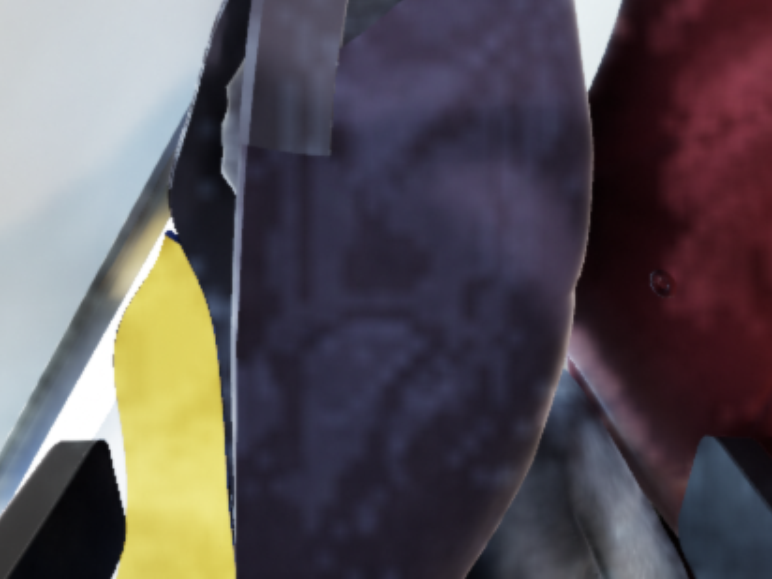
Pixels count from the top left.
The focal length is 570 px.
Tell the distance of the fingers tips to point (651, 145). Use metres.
0.062 m
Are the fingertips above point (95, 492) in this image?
yes
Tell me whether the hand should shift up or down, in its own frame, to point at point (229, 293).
down
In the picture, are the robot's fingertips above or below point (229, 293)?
below
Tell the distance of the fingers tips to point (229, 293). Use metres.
0.100 m
